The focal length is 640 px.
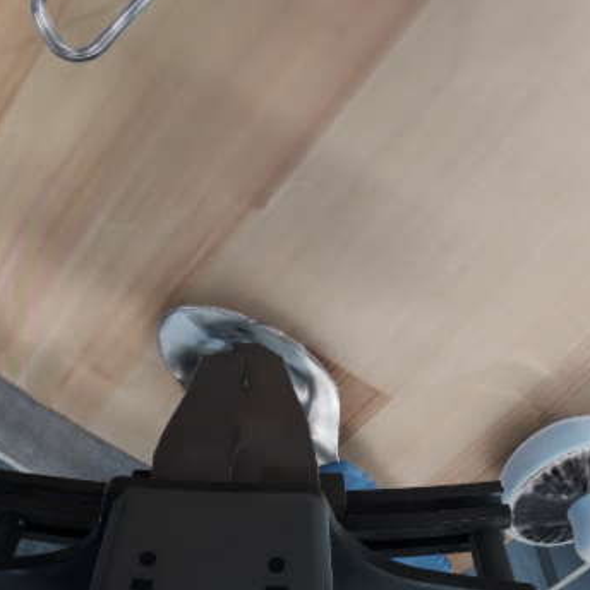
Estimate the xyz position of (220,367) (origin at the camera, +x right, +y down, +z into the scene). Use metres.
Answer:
(-0.016, 0.016, 0.137)

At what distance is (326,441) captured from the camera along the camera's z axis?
0.538 feet

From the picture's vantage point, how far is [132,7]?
88 mm

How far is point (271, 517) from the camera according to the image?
75mm

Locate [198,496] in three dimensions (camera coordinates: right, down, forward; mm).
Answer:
(-12, 26, 78)

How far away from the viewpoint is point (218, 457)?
0.112m

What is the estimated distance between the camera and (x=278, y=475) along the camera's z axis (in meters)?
0.110

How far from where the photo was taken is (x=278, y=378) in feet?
0.444

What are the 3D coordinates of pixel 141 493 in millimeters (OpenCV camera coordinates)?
(-19, 26, 78)

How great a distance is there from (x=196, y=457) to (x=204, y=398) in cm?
1.8

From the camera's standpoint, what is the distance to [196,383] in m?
0.132

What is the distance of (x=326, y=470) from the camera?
165mm

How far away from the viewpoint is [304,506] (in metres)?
0.077
